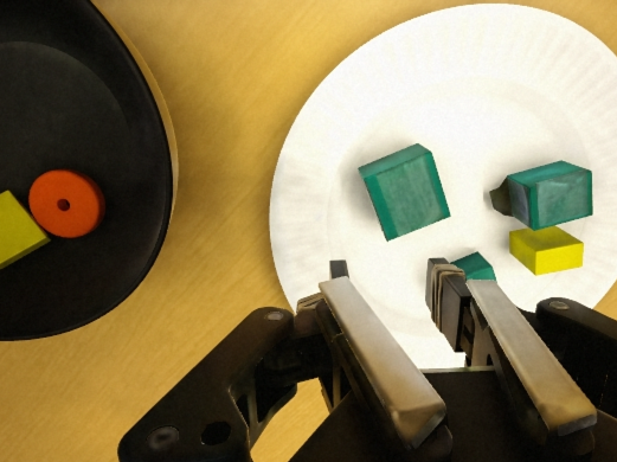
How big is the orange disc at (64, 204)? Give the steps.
Actual span ≈ 3.8 cm
Edge pixels: (42, 227), (91, 178)
Span in pixels = √((91 − 42)² + (227 − 178)²) = 69 px
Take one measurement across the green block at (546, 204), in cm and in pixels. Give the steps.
Actual span ≈ 3.7 cm
Edge pixels: (536, 167), (552, 226)
Span in pixels = √((552 − 536)² + (226 − 167)²) = 61 px
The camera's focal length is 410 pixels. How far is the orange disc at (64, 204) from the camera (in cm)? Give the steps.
Depth = focal length × actual span / span in pixels = 410 × 3.8 / 69 = 22.6 cm
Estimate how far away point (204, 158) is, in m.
0.230
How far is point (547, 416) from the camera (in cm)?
7.0
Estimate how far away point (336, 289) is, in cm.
11.8
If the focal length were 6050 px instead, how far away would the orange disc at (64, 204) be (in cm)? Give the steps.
Depth = focal length × actual span / span in pixels = 6050 × 3.8 / 69 = 333.2 cm
